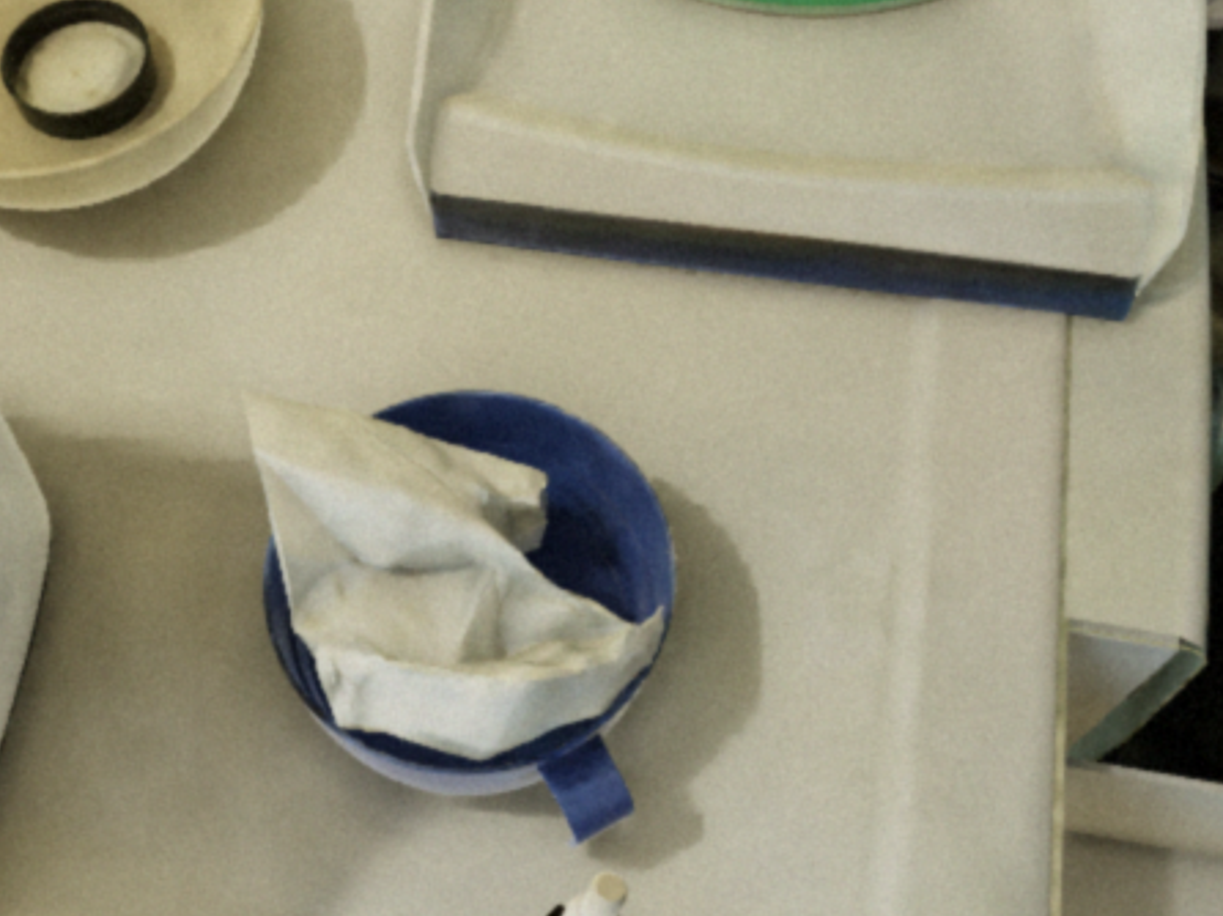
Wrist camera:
Q1. How broad is the round lid at (97, 91)?
A1. 50 millimeters.

